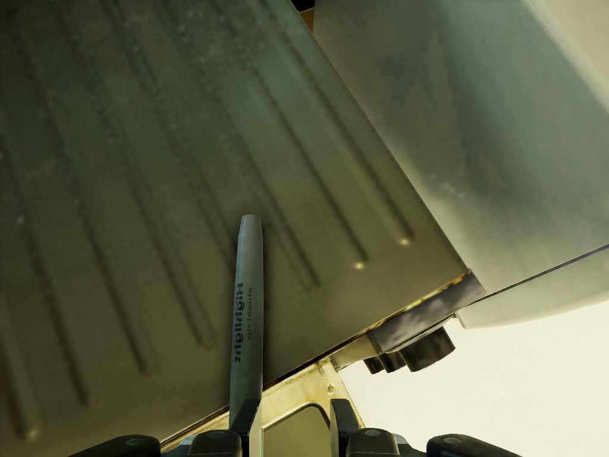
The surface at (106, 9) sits 270 mm from the camera.
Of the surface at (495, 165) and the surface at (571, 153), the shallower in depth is the surface at (571, 153).
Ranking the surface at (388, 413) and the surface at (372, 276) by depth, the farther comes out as the surface at (388, 413).
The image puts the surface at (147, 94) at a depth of 250 mm.
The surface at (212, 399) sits 197 mm from the camera.
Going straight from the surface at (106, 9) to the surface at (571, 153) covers 290 mm.
